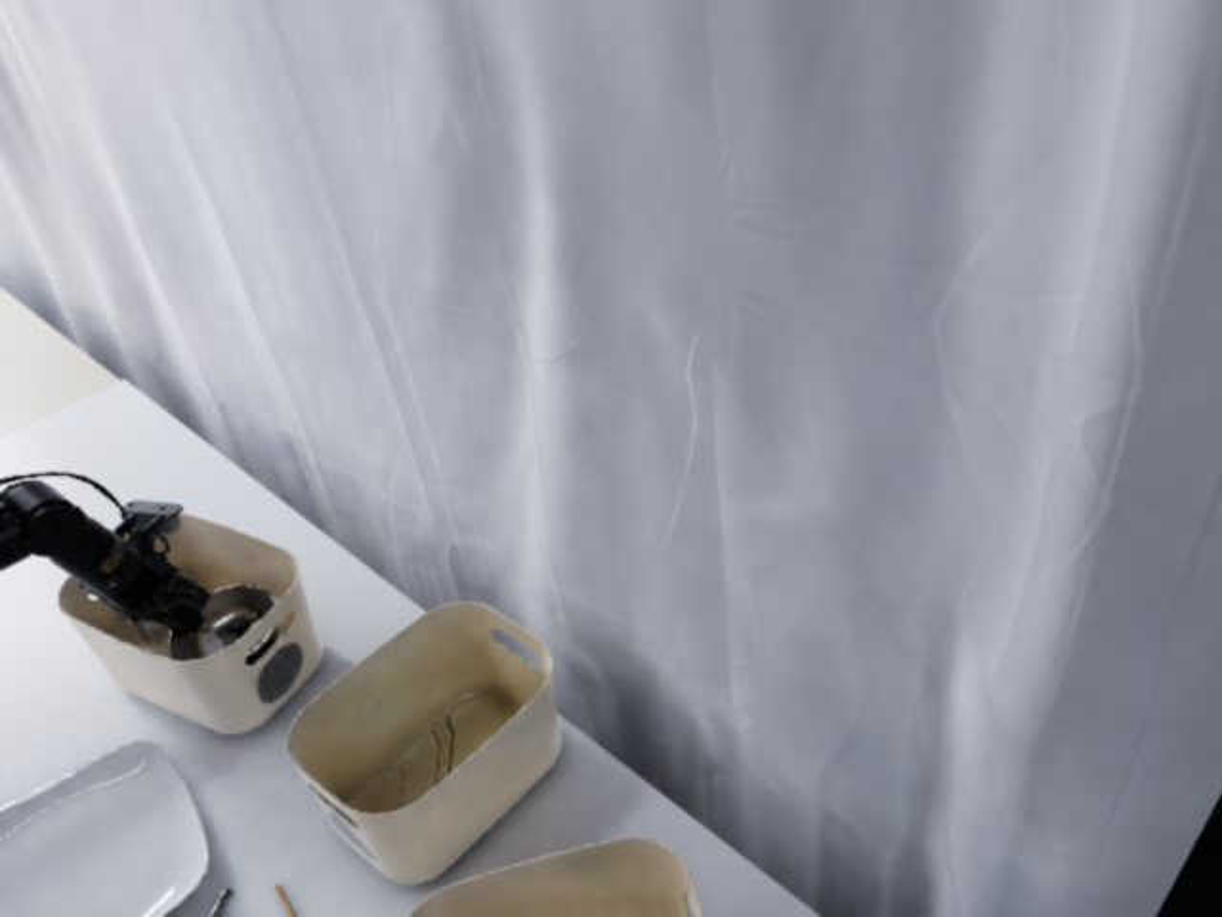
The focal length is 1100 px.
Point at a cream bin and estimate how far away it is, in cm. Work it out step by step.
Location: (411, 789)
Endpoints: (366, 657), (506, 809)
Apparent span = sqrt((506 - 366)^2 + (809 - 657)^2) = 207 px
Real span ≈ 21.4 cm
Distance = focal length * real span / apparent span = 1100 * 21.4 / 207 = 113.7 cm
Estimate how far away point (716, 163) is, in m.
0.741
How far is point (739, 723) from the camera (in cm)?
112.0
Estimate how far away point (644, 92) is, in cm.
74.7
